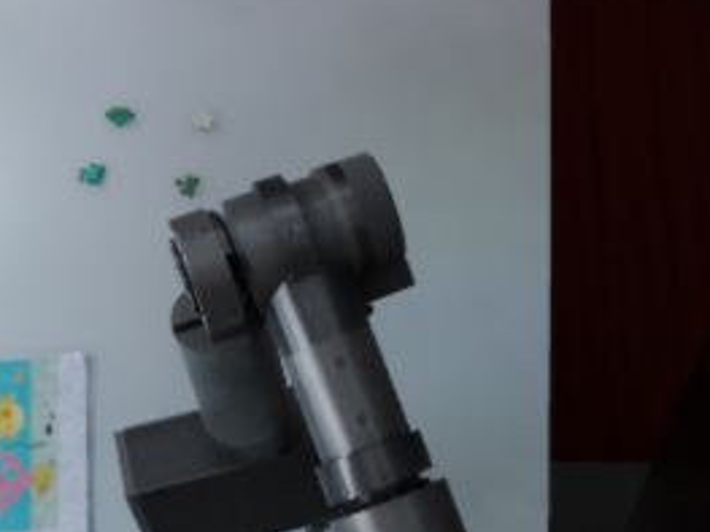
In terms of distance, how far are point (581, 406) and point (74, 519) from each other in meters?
1.000

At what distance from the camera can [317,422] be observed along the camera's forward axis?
28.06 inches

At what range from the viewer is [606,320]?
1951mm

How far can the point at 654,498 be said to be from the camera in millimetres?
1363

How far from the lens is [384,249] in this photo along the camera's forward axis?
28.45 inches

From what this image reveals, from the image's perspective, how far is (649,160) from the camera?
2.082m

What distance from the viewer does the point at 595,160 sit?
2.081 meters

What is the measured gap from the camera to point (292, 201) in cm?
71.1

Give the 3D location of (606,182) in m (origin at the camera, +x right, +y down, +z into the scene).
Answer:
(0.337, -0.111, 2.063)

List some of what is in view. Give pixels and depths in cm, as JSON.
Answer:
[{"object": "printed cartoon picture sheet", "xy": [22, 433], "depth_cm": 103.4}]

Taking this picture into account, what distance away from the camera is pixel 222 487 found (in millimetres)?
840

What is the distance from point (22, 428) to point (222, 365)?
1.086 feet

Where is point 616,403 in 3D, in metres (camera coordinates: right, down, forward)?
(0.326, 0.171, 1.888)
